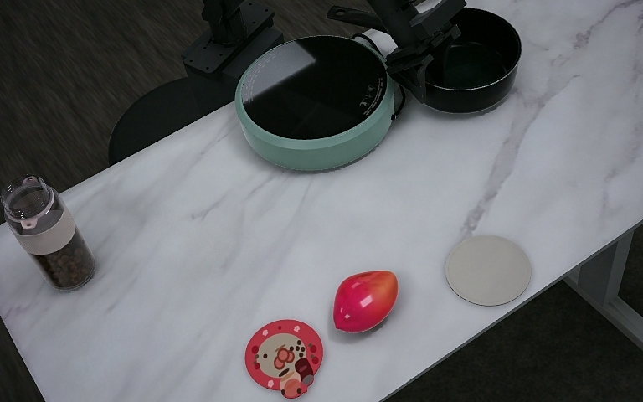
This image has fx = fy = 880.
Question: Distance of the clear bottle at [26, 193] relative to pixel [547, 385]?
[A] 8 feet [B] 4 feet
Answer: [B]

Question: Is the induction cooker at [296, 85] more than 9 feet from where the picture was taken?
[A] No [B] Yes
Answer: [A]

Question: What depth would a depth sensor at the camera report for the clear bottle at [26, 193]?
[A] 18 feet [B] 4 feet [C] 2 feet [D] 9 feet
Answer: [B]

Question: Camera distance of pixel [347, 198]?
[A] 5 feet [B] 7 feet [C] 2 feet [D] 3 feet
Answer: [A]

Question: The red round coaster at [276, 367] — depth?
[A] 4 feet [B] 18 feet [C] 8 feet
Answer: [A]

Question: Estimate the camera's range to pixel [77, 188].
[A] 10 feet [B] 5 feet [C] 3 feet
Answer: [B]

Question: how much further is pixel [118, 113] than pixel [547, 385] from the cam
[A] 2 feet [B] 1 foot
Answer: [A]

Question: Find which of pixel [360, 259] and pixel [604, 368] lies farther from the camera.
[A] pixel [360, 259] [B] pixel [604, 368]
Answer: [B]

